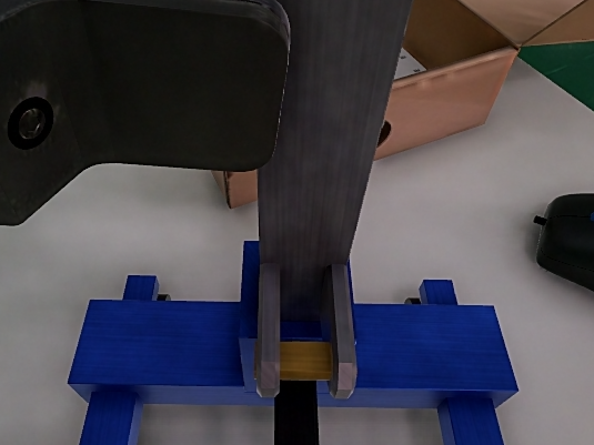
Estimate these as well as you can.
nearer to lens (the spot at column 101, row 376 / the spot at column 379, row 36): the spot at column 379, row 36
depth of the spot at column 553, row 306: 23.2 cm
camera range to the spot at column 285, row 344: 10.0 cm
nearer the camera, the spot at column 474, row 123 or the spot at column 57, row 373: the spot at column 57, row 373
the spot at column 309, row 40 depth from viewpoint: 6.3 cm
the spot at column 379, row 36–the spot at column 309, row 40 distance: 0.9 cm
